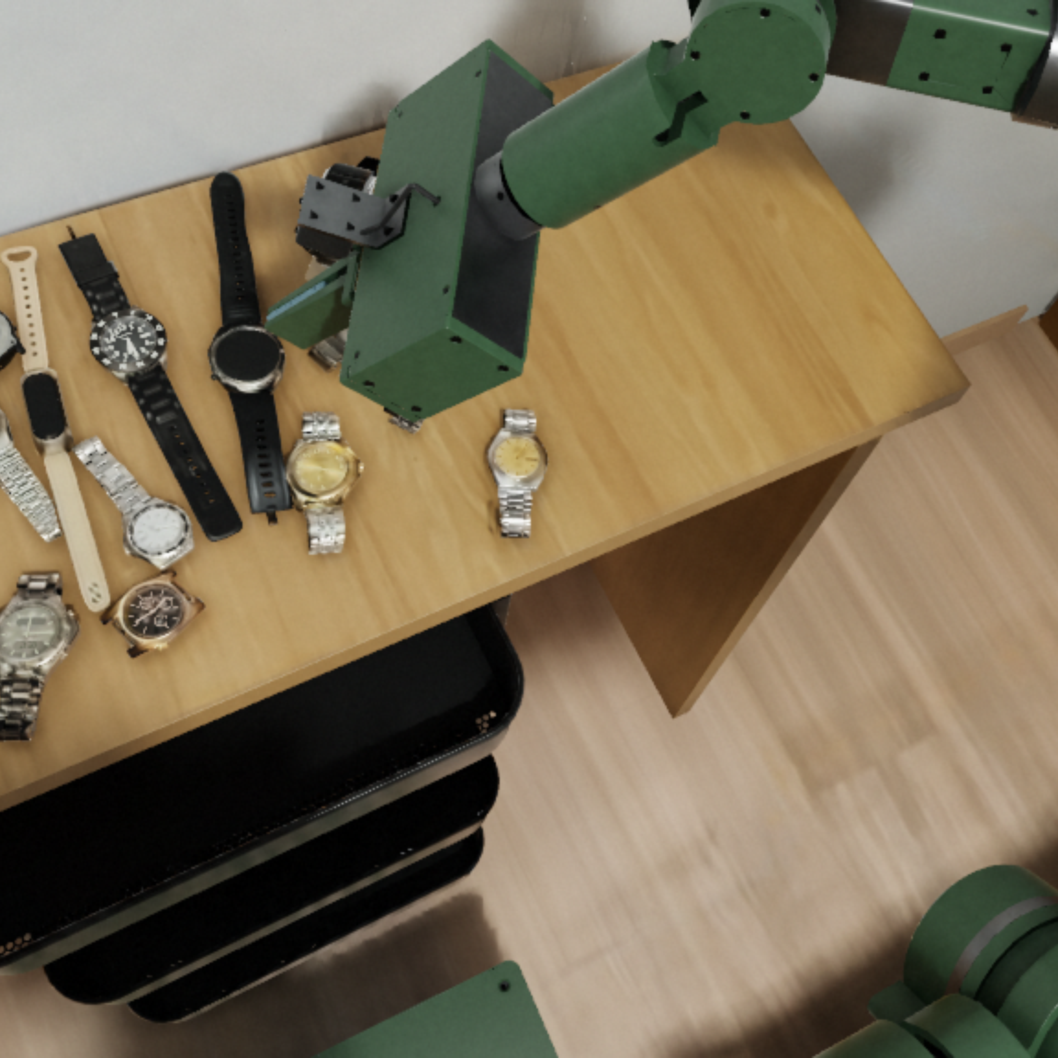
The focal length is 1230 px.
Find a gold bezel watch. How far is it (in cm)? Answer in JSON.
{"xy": [307, 472], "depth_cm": 74.1}
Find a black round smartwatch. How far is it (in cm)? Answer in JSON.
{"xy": [252, 381], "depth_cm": 76.3}
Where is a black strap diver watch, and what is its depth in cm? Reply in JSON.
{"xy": [120, 342], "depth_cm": 76.0}
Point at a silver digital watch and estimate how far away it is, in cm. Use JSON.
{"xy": [24, 654], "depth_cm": 66.4}
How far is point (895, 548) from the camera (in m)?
1.76
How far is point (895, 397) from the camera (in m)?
0.85
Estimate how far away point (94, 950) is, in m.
1.06
